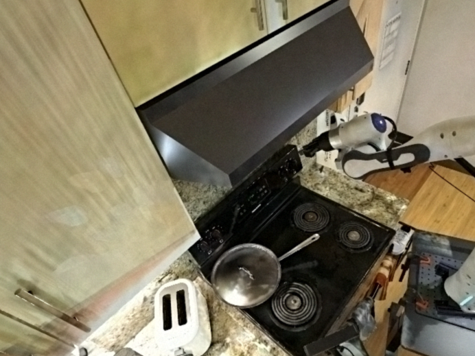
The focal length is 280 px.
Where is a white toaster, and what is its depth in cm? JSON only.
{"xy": [193, 330], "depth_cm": 104.5}
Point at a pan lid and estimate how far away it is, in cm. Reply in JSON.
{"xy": [244, 285], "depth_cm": 121.7}
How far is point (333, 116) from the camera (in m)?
1.006
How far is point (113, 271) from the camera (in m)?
0.649
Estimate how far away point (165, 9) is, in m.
0.490
